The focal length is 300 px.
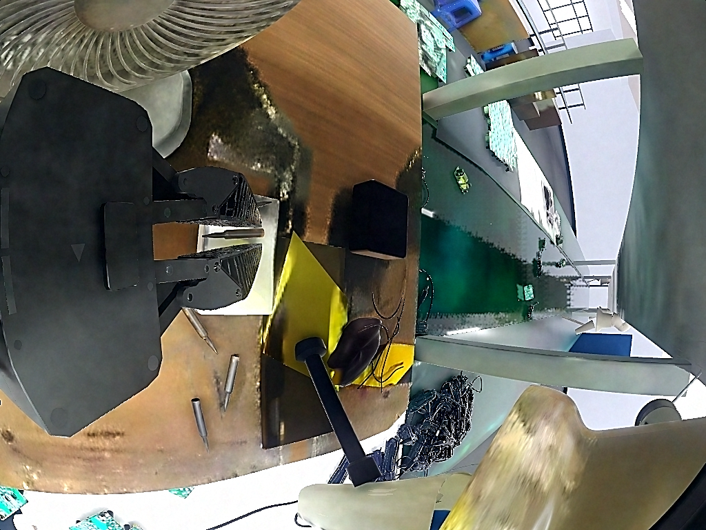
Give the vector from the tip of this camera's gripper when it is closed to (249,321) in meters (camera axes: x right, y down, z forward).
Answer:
(-0.012, 0.063, 0.018)

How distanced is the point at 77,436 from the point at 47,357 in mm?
175

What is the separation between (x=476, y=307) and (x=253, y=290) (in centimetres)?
61.8

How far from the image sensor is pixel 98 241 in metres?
0.053

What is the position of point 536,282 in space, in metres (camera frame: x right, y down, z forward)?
(0.810, 0.078, 1.171)

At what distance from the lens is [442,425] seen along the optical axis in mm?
537

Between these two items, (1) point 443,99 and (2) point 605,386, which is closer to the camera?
(2) point 605,386

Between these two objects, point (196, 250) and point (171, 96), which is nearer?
point (171, 96)

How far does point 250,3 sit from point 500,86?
0.500 metres

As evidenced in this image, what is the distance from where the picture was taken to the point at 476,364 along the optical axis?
42.2 centimetres

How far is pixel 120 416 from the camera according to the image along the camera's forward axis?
0.475 feet

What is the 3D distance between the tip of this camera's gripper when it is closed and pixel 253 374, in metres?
0.108

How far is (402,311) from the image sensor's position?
1.136ft

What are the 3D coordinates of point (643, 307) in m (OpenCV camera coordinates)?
(0.848, 0.124, 0.592)

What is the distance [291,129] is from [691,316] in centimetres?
52.8

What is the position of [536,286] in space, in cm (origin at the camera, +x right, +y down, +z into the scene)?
(81.1, 9.6, 117.1)

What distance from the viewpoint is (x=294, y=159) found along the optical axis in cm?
24.9

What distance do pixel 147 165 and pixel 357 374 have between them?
10.39 inches

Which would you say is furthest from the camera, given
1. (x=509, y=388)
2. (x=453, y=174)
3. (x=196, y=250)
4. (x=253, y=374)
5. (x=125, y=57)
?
(x=509, y=388)

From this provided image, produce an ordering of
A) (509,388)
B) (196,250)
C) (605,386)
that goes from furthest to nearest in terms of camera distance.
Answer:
(509,388), (605,386), (196,250)

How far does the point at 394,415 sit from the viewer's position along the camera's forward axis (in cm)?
33.6

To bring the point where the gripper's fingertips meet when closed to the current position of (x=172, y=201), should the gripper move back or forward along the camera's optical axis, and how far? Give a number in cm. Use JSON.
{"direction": "back", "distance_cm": 10.4}

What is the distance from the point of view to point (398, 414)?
0.340 m

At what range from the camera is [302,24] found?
0.250 meters

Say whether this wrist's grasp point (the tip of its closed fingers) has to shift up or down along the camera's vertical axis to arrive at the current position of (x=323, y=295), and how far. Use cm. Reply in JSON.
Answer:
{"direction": "down", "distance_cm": 4.7}

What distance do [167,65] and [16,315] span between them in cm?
14.4

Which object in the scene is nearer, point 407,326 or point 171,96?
point 171,96
